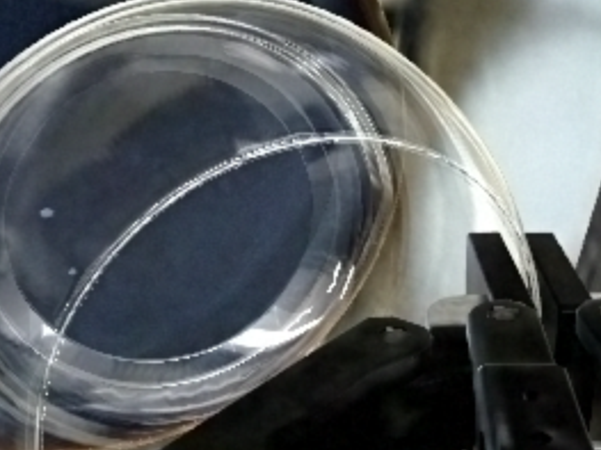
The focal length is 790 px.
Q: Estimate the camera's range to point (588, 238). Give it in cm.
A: Maybe 21.9 cm.
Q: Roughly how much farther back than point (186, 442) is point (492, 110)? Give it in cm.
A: Point (492, 110) is 16.4 cm farther back.
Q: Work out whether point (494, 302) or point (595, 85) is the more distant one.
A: Point (595, 85) is the farther one.
